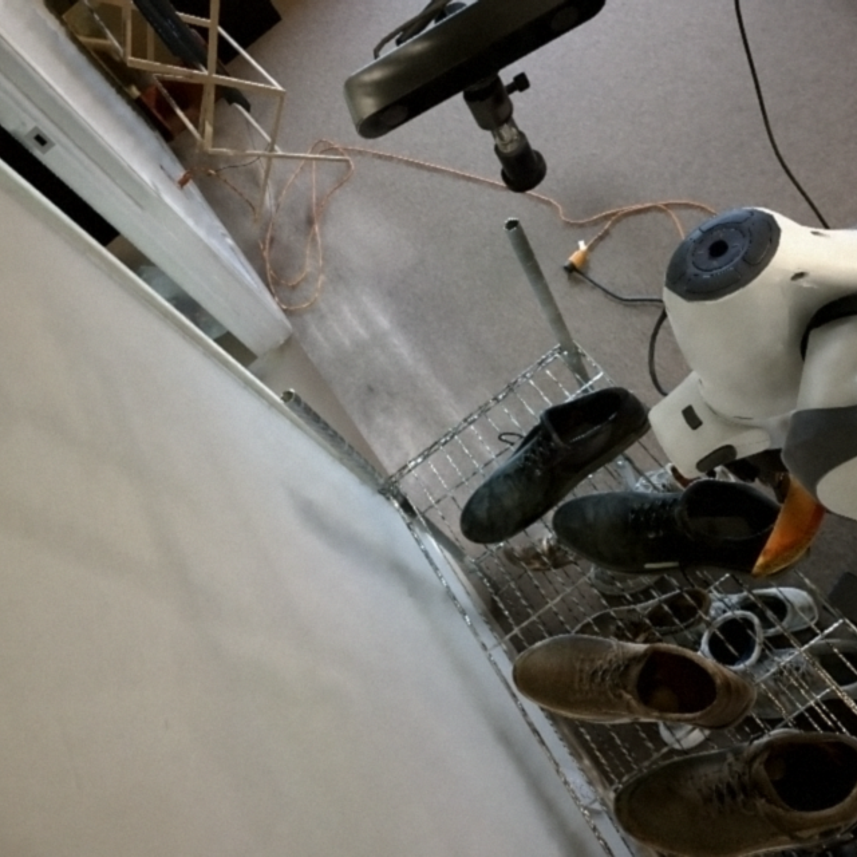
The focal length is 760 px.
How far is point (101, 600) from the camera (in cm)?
45.1
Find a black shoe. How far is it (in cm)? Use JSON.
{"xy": [596, 525], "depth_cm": 100.7}
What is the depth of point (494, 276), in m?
2.149
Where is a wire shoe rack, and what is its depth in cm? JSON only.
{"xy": [311, 421], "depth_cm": 106.4}
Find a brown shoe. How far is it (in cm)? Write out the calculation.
Location: (688, 814)
Edges: (788, 733), (795, 848)
Span in the image = √((795 − 788)² + (848 − 733)²) = 115 px
True span ≈ 11.4 cm
Distance from the camera = focal length × true span / span in the image = 760 × 11.4 / 115 = 75.3 cm
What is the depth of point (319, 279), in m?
2.441
